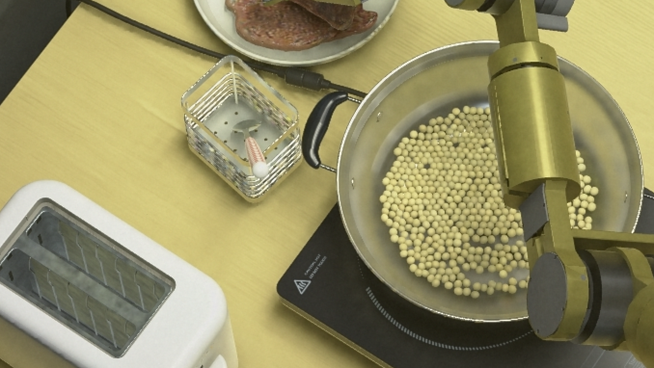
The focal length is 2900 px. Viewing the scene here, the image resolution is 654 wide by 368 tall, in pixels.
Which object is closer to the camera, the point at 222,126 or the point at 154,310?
the point at 154,310

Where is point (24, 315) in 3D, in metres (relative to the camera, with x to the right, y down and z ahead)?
(-0.262, 0.114, 2.529)

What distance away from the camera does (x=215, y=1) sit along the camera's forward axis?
282.2 centimetres

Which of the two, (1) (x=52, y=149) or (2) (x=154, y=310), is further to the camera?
(1) (x=52, y=149)

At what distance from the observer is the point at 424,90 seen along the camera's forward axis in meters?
2.683

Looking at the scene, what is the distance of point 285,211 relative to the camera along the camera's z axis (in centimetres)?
273.9

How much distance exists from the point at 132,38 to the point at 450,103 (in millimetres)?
330

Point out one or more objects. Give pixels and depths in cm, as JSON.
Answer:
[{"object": "silver steel pan", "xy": [429, 98], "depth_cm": 269.4}, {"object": "black power cord", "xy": [307, 81], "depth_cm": 276.1}, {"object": "white toaster", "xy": [156, 332], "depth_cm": 251.9}, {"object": "silver wire utensil basket", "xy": [199, 132], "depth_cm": 276.4}]

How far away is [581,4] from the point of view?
2.817 metres

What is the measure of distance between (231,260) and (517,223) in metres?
0.271

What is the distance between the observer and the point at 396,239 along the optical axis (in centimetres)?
265.7

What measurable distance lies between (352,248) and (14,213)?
31.7 cm

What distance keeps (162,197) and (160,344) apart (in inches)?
10.48

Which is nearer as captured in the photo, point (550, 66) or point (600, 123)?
point (550, 66)

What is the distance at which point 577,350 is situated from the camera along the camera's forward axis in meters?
2.622

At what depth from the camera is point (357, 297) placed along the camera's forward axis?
8.687 ft

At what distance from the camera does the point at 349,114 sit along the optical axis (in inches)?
109.34

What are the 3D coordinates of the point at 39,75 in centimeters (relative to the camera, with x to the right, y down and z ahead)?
(-27.7, -10.5, 280.2)
